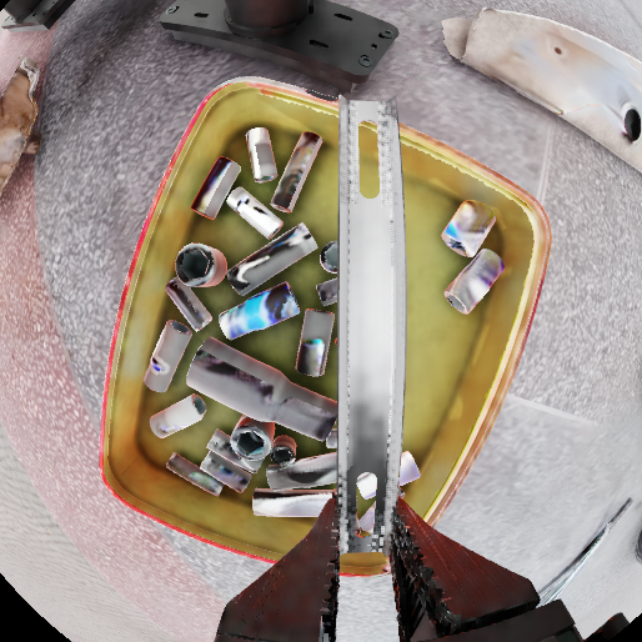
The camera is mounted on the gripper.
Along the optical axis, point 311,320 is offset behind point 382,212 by 0.085 metres.
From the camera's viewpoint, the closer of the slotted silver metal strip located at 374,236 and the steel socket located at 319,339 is the slotted silver metal strip.
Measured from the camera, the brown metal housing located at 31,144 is 0.158 metres away.
